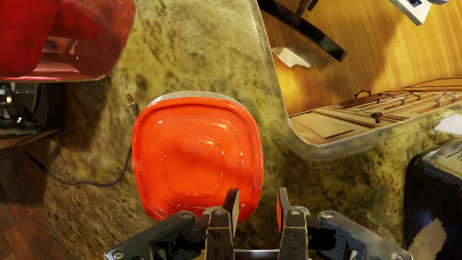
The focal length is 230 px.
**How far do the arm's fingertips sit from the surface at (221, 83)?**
8.1 inches.

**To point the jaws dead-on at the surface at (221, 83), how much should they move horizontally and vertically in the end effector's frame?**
2.1 inches left, 3.9 inches up.

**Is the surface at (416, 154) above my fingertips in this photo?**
Yes.

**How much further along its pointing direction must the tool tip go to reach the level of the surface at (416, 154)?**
6.6 inches.

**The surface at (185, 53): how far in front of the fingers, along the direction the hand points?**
6.8 inches.

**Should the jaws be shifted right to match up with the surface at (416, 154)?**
Yes.

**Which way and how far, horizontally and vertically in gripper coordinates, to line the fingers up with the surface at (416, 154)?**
11.1 inches right, 0.6 inches down.

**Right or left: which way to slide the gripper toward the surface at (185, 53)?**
Left.

